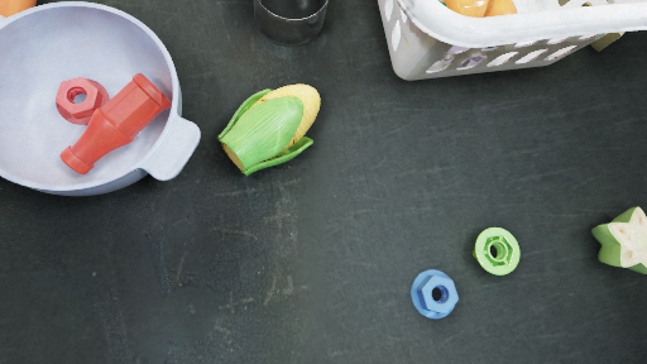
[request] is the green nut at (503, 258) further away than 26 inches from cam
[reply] No.
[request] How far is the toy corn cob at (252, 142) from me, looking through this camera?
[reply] 10.6 inches.
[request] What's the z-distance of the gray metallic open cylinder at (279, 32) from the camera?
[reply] 12.4 inches.
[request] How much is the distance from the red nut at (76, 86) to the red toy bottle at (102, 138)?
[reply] 1.9 inches.
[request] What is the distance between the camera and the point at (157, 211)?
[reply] 11.4 inches.
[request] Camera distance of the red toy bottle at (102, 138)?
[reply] 10.6 inches.
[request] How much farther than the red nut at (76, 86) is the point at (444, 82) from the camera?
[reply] 2.4 inches.
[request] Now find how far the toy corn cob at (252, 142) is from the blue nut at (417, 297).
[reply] 6.3 inches.
